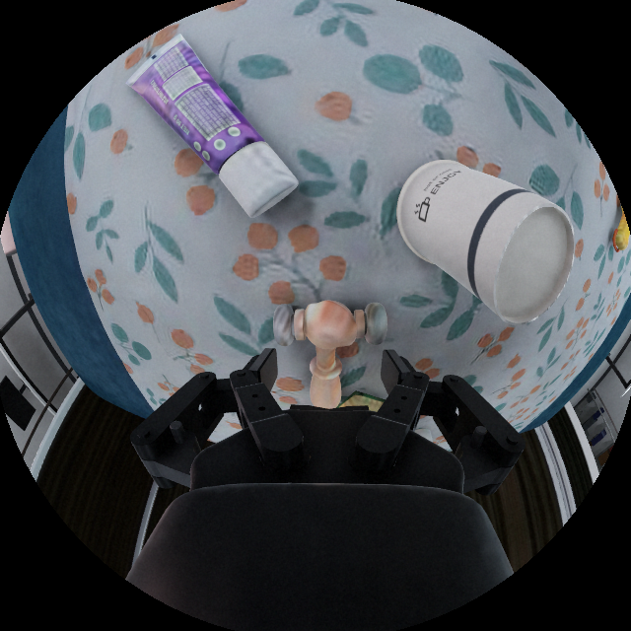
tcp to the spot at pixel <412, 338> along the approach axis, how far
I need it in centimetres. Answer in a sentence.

The approach depth from the fingertips to the spot at pixel <412, 338> is about 4.3 cm.

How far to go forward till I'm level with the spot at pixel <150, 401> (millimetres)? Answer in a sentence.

Along where the gripper points, the separation between its tips and the spot at pixel <150, 401> is 106 mm.

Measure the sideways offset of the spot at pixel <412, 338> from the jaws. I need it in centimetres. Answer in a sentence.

The off-center distance of the spot at pixel <412, 338> from the gripper centerline is 7.5 cm right.

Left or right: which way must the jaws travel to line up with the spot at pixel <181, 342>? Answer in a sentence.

Relative to the gripper, the spot at pixel <181, 342> is on the left.

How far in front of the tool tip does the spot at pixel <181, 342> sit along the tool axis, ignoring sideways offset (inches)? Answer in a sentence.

Moving straight along its axis, the tool tip reaches the level of the spot at pixel <181, 342> after 1.8 in.

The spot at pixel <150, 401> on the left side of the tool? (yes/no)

yes

